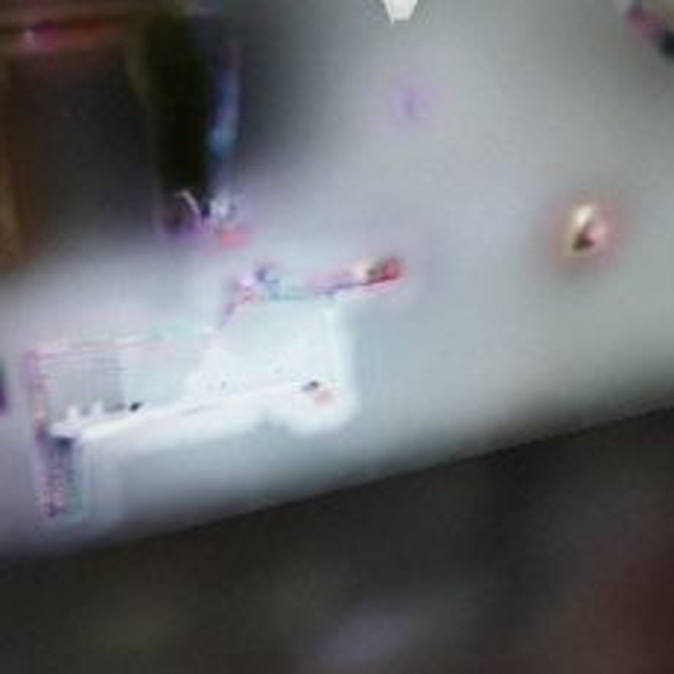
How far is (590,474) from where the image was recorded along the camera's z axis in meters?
1.162

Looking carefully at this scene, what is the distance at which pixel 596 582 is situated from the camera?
126.9cm

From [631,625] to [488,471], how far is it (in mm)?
373

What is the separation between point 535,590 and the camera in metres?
1.238

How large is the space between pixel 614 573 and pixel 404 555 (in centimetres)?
28.4

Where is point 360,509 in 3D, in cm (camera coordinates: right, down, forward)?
(2.3, 15.9, 107.3)

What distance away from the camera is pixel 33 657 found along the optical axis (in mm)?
1035

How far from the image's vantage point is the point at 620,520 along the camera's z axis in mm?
1222

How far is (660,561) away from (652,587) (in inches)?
1.63

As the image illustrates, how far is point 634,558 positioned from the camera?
1270 millimetres

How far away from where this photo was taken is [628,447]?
116.0 centimetres

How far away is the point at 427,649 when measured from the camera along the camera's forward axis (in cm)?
122.8

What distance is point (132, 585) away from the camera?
1027 millimetres

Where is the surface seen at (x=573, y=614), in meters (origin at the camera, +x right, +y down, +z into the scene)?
(0.266, 0.310, 1.287)

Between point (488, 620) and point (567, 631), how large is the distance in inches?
4.78

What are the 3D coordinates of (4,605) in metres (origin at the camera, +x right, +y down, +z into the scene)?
(-0.275, 0.223, 0.989)
